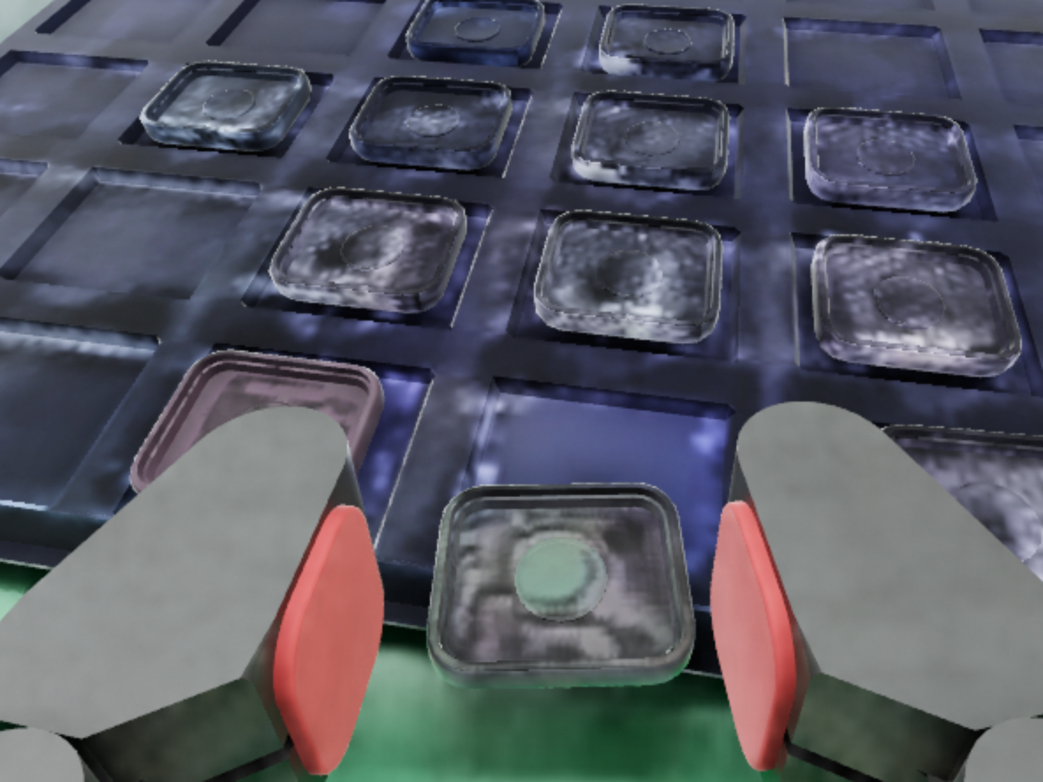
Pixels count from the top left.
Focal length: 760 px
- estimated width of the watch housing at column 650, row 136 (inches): 1.9
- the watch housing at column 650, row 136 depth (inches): 9.7
